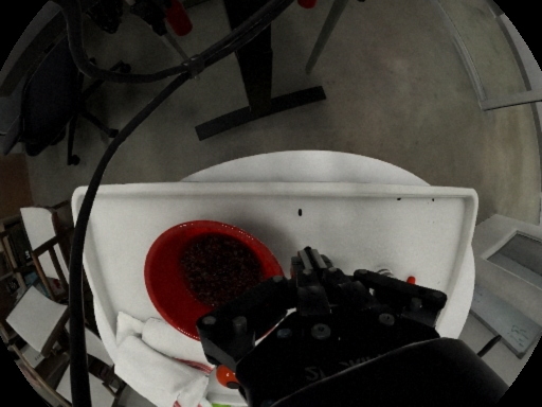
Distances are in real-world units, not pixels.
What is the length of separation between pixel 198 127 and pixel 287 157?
29.98 inches

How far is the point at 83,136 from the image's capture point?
0.889 m

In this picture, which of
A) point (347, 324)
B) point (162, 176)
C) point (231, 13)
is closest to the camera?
point (347, 324)

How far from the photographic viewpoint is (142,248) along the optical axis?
0.247m

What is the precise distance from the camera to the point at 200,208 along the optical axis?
9.42 inches

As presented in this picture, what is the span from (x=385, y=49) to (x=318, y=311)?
1385 mm

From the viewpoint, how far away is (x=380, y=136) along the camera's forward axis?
3.065 ft

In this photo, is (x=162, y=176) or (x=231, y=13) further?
(x=162, y=176)

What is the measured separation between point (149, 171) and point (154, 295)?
0.930m

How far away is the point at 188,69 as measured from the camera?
95 millimetres

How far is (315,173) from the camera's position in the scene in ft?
0.790

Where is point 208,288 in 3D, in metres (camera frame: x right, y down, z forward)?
(-0.079, 0.107, 0.237)

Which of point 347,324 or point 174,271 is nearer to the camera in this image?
point 347,324

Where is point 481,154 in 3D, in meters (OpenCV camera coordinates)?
(1.573, -0.368, 0.949)

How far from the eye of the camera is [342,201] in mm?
241

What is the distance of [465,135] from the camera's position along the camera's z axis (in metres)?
0.929

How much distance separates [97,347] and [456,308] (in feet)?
5.382
